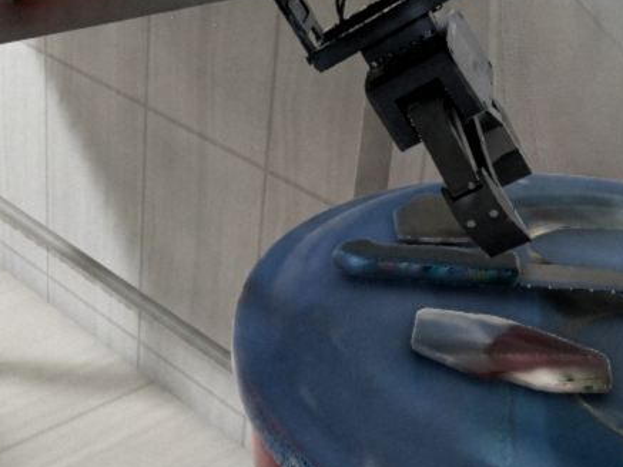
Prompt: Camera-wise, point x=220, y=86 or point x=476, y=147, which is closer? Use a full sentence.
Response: Point x=220, y=86 and point x=476, y=147 differ in depth, and the closer of them is point x=476, y=147.

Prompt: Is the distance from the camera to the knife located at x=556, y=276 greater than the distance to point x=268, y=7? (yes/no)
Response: No

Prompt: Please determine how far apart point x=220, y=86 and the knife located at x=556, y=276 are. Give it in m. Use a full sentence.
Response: Between point x=220, y=86 and the knife located at x=556, y=276, the distance is 0.831 m.

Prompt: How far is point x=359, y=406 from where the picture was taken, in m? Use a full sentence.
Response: The range from the camera to point x=359, y=406 is 0.721 m.

